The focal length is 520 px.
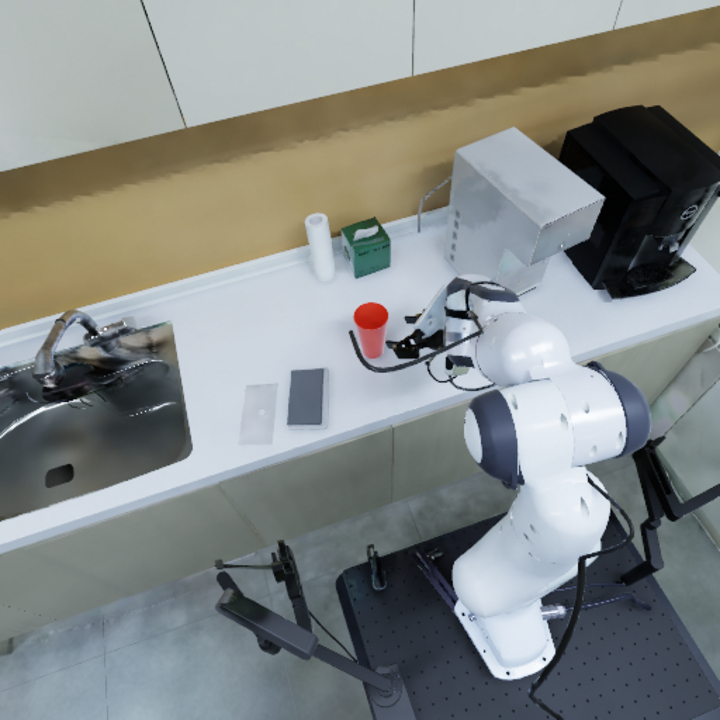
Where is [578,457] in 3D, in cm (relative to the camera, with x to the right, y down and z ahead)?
(25.4, 11.4, 60.8)

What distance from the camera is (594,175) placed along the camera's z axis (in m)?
1.34

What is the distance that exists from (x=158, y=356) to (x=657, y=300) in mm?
1410

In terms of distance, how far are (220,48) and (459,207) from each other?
0.75m

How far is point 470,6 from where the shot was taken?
87.8 cm

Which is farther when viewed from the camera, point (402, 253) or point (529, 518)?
point (402, 253)

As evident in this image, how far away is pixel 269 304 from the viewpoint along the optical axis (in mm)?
1532

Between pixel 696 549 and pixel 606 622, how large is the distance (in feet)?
3.42

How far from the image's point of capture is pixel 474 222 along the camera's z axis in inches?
52.79

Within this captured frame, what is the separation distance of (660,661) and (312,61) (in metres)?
1.34

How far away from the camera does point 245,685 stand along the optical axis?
5.693ft

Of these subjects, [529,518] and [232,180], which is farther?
[232,180]

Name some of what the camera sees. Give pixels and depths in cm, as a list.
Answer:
- white paper towel roll (322, 263): 150.4 cm
- dark grey rectangular slab (310, 412): 129.9 cm
- red cup (371, 343): 133.4 cm
- silver rectangular box (525, 217): 114.6 cm
- green tissue box (359, 251): 147.8 cm
- faucet (54, 374): 115.9 cm

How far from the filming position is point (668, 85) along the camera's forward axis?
157.0 centimetres

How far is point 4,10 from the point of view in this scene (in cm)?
69.0

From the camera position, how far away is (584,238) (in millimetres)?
1239

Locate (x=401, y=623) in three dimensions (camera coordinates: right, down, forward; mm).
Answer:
(91, 579, 1146)

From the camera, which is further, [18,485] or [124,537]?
[18,485]
